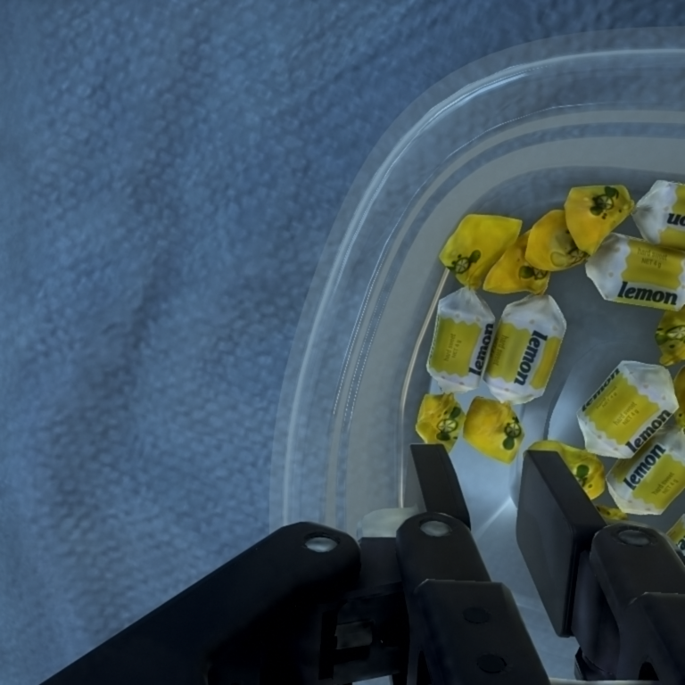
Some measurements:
The distance from the camera to the sweet at <536, 326> comes out to 189 mm.
Seen from the camera, the wrapped candy at <466, 250> lies at a depth of 194 mm.
The additional distance from the camera to the spot at <1, 114>, beyond the spot at <598, 659>, is 85 mm.
Going straight from the spot at <156, 450> to the spot at <235, 573> covers 127 mm.
Seen from the camera, the spot at <307, 264> lies at a depth of 205 mm.
